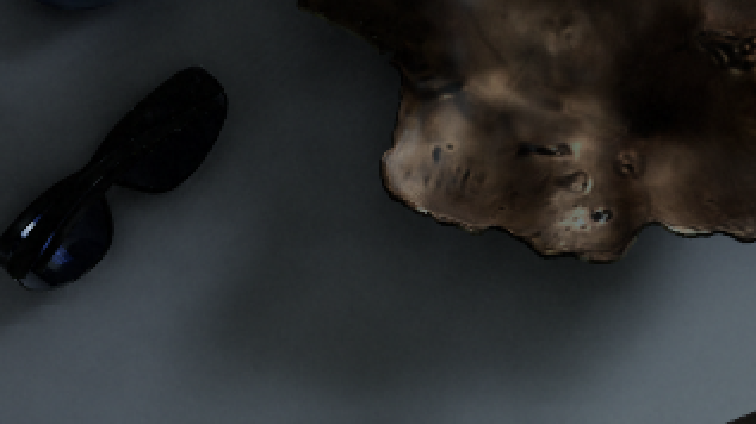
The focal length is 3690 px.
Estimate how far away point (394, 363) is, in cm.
173.6
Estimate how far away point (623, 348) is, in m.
1.738
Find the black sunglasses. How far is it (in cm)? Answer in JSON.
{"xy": [32, 258], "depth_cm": 169.8}
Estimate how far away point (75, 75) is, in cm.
177.5
